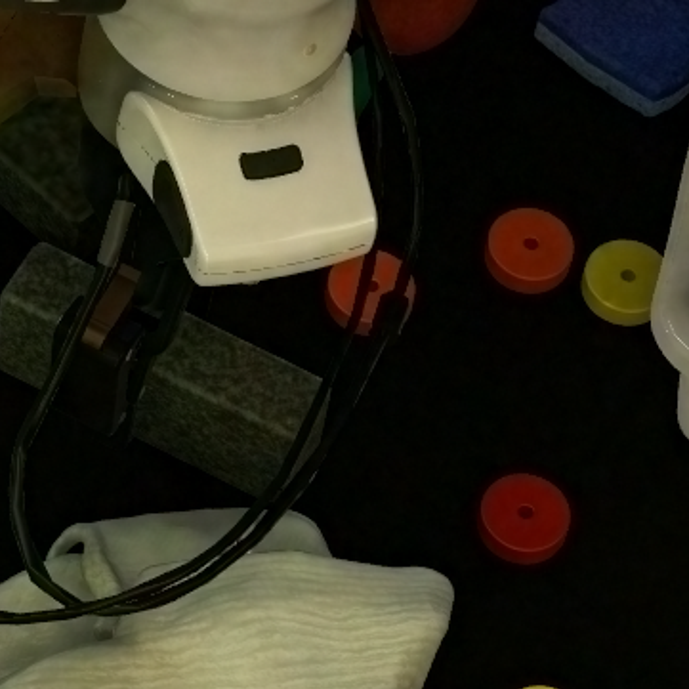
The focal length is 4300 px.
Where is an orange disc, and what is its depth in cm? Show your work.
Location: (546, 254)
Opposite edges: (487, 240), (572, 261)
Span in pixels = √((572 - 487)² + (261 - 240)²) = 88 px
Physical span ≈ 3.5 cm
Distance from the camera = focal length × physical span / span in pixels = 4300 × 3.5 / 88 = 171.0 cm
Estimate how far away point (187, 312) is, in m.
1.641
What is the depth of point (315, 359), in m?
1.690
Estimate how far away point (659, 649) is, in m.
1.637
